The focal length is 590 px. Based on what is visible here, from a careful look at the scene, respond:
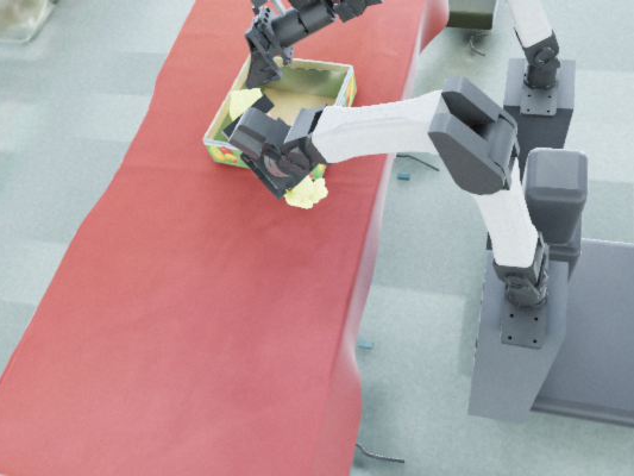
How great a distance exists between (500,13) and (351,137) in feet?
6.48

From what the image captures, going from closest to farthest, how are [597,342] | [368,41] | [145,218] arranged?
[145,218] → [368,41] → [597,342]

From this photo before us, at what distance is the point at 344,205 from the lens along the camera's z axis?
1170 mm

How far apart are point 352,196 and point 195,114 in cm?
45.0

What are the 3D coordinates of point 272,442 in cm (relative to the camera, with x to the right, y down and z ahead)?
(-7.1, 33.1, 96.2)

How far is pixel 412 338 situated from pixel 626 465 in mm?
654

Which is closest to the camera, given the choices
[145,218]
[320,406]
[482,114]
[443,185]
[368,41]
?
[482,114]

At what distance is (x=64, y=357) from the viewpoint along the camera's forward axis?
111.3cm

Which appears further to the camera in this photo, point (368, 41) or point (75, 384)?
point (368, 41)

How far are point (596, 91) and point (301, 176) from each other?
1608 mm

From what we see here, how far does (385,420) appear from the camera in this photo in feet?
5.53

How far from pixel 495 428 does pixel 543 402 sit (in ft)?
0.56

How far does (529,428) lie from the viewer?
1602 millimetres

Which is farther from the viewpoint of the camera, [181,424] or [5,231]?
[5,231]

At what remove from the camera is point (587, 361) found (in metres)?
1.54

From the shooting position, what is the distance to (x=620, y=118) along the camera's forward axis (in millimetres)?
2060

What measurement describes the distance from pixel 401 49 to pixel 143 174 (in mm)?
650

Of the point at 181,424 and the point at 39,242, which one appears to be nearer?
the point at 181,424

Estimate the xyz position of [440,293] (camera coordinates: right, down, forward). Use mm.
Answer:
(391, 175, 1852)

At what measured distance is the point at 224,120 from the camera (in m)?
1.28

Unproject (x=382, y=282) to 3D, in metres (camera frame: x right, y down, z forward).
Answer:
(0.212, 0.145, 1.908)

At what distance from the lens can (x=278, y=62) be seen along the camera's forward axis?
4.333 ft

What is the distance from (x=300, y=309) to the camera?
1.07m
